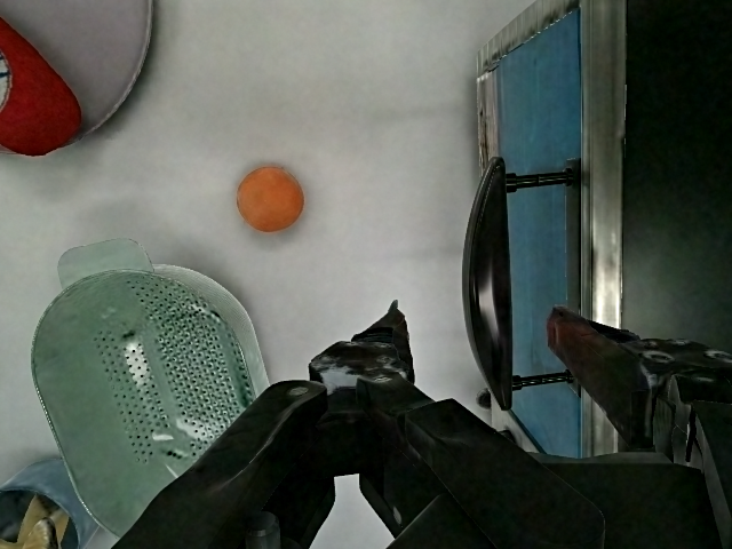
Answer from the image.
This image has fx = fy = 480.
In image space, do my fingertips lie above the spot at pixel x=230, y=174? No.
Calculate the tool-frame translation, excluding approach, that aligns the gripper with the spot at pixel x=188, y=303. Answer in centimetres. Move the gripper 23.2 centimetres to the left and 6.6 centimetres down.
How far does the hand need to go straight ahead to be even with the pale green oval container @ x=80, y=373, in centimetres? 20.9 centimetres.
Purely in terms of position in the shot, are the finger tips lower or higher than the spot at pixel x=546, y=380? In the shot, the finger tips appear higher than the spot at pixel x=546, y=380.
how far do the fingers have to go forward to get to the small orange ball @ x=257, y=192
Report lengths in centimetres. 22.5 centimetres from the fingertips.
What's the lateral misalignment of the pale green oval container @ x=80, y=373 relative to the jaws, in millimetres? Around 318 millimetres to the left.
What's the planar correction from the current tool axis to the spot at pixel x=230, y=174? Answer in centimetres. The in-plane displacement from the gripper axis to the spot at pixel x=230, y=174 amounts to 18.5 centimetres to the left and 5.9 centimetres up.
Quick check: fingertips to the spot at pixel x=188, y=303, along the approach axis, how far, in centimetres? 25.5 centimetres along the approach axis.
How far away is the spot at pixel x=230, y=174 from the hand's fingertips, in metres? I'd put it at 0.327 metres.
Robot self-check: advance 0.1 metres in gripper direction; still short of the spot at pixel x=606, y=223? no
